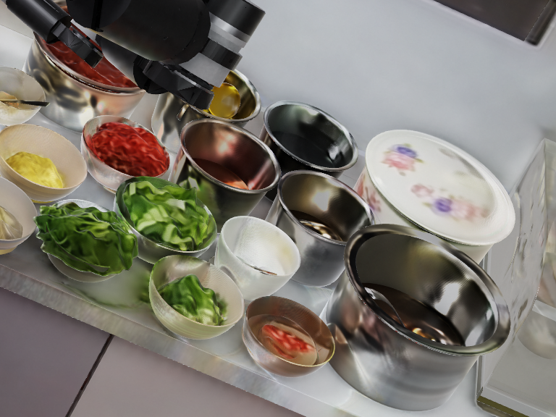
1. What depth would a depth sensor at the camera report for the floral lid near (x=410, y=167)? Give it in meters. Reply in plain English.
The distance between the lens and the floral lid near (x=410, y=167) is 3.90m.
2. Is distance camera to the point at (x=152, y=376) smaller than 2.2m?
No
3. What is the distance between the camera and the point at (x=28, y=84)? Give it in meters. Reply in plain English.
The point at (x=28, y=84) is at a depth of 3.83m.
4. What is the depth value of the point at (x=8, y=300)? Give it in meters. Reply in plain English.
The depth of the point at (x=8, y=300) is 3.61m.
